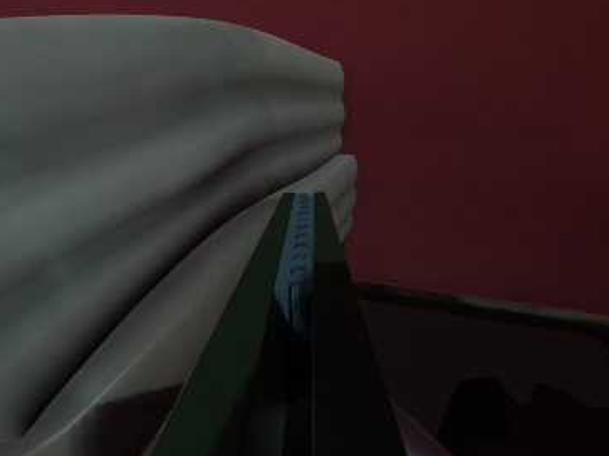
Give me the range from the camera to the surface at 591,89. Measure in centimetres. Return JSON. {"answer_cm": 24.7}
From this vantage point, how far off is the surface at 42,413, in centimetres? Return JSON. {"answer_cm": 7.2}
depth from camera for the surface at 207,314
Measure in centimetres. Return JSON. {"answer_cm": 9.7}
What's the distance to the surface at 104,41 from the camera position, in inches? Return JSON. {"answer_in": 3.0}
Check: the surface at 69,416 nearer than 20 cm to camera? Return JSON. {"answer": true}
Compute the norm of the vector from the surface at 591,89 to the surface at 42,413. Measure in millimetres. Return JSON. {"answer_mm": 431}
